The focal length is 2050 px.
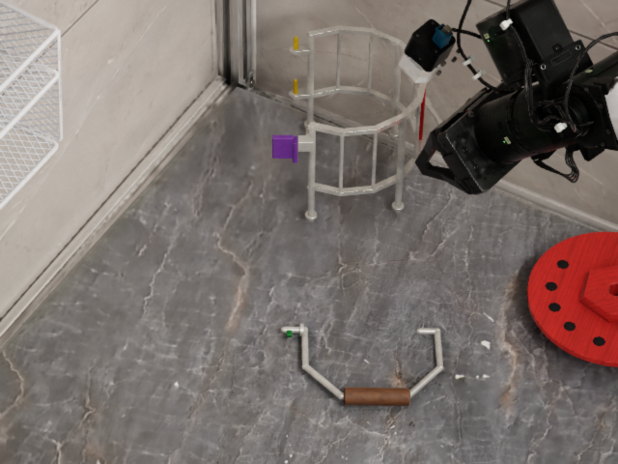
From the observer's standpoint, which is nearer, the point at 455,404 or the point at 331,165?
the point at 455,404

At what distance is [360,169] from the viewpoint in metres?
2.067

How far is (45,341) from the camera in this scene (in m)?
1.907

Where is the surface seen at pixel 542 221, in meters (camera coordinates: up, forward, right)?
(0.010, 2.021, 0.230)

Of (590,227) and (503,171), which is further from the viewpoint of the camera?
(590,227)

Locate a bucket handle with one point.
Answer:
(369, 394)

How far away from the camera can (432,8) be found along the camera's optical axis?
2.021m

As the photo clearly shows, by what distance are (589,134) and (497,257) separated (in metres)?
0.340

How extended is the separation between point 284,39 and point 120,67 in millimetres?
231

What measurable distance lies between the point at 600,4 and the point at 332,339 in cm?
40.0

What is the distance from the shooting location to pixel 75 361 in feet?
6.202

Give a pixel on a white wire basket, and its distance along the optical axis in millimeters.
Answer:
(20, 126), 1677 millimeters

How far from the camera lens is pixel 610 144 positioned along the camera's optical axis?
165.1 cm

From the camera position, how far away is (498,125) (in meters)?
1.766

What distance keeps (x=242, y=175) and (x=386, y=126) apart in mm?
202

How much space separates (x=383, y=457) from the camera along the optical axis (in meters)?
1.817

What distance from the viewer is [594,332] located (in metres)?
1.879

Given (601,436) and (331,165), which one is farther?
(331,165)

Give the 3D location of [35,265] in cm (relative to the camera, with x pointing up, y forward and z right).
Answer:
(-3.2, 197.5, -26.4)
